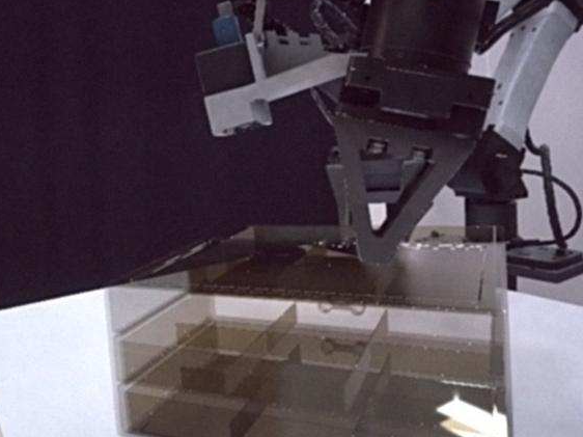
shallower of the clear brown box at column 306, row 343 and the point at column 547, row 199 ... the clear brown box at column 306, row 343
more distant: the point at column 379, row 124 or the point at column 202, row 226 ... the point at column 202, row 226
real distance the point at column 72, row 309 to the clear brown box at column 306, row 343 ... 42.0 centimeters
depth of the point at column 72, row 309 ... 61.8 centimeters
direct distance the point at column 204, row 31–the point at column 269, row 121 ... 148.9 centimeters
